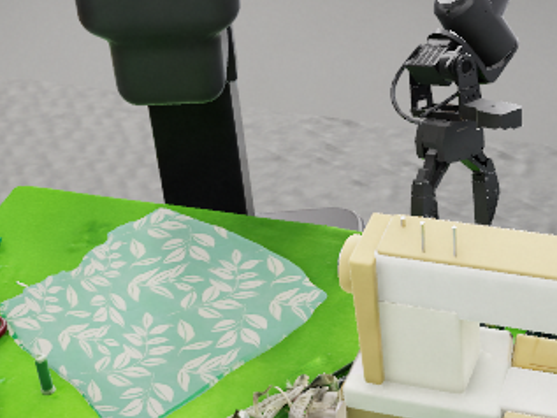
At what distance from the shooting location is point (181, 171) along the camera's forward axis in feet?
9.618

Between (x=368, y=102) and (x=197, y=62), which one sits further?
(x=368, y=102)

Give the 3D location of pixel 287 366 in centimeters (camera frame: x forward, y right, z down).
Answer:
(232.2, 1.2, 22.5)

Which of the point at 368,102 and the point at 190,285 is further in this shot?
the point at 368,102

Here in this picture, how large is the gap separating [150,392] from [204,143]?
0.709 metres

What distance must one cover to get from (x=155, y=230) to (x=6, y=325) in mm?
308

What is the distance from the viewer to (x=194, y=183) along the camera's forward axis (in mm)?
2948

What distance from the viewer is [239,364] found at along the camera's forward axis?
91.79 inches

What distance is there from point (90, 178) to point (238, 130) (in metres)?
1.230

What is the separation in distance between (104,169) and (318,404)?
200.8 cm

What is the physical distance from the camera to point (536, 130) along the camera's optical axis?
4.072m

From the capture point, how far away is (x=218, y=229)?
8.525 ft

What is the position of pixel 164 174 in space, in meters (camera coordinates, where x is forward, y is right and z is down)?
(2.937, -0.207, -0.062)

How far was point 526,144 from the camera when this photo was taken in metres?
4.028

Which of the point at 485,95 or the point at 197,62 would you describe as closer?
the point at 197,62

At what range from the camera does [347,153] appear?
4.075m

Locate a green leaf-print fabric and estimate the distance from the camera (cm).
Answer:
(143, 299), 247.1 cm

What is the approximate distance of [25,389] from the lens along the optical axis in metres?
2.336
